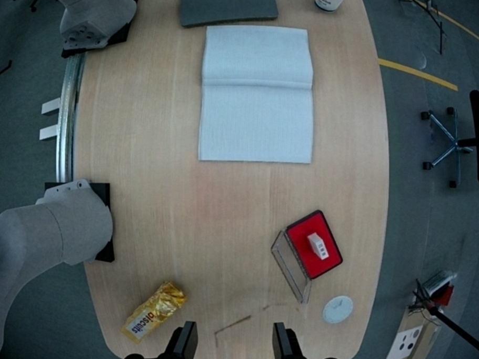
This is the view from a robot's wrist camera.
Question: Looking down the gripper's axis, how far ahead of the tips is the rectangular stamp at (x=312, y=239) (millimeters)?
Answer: Approximately 237 millimeters

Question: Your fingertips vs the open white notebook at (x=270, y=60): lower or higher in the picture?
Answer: Lower

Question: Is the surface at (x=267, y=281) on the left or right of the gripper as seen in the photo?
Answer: Right

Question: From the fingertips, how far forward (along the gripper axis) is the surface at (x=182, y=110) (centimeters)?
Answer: Approximately 28.8 centimeters

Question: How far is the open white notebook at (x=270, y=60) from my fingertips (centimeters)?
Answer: Approximately 42.9 centimeters

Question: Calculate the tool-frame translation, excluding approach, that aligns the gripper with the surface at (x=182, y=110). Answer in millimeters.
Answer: Left: 111 millimeters, up: 241 millimeters

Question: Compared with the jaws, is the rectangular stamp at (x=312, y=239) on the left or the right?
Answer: Right

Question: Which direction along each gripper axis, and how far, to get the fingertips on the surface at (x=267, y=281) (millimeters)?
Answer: Right: 54 millimeters, down: 99 millimeters, forward: 292 millimeters

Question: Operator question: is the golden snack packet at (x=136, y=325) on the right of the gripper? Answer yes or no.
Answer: No

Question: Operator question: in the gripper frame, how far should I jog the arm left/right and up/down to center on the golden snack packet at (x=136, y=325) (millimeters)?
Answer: Left: 227 millimeters, down: 204 millimeters

